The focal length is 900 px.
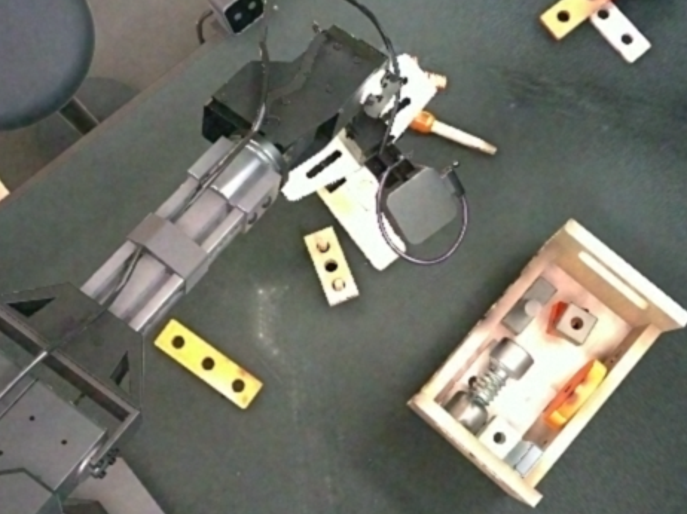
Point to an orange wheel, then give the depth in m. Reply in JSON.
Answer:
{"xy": [576, 394], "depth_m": 0.761}

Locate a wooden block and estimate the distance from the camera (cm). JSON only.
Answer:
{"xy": [323, 257], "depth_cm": 85.0}

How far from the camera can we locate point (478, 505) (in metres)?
0.830

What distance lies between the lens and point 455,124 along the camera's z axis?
0.894m

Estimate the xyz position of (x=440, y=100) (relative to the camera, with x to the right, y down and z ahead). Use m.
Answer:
(0.098, -0.158, 0.899)

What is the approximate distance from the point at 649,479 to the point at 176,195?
546mm

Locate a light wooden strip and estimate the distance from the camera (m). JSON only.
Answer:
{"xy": [620, 24], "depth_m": 0.899}

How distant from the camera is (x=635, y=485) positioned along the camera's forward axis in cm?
82.9

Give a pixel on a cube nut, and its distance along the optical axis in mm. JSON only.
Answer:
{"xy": [565, 323], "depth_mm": 794}

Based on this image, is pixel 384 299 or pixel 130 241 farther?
pixel 384 299

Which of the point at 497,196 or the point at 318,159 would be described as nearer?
the point at 318,159

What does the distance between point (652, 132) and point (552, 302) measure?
0.662 ft

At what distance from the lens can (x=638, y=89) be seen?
0.893 meters

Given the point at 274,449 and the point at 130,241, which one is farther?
the point at 274,449

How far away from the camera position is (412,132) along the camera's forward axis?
2.933 feet

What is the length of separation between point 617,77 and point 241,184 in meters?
0.516

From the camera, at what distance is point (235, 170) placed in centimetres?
52.9

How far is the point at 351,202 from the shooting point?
0.875 meters

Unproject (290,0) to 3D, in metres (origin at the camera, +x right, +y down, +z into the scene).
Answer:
(-0.054, -0.265, 0.923)

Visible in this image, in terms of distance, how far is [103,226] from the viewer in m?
0.889
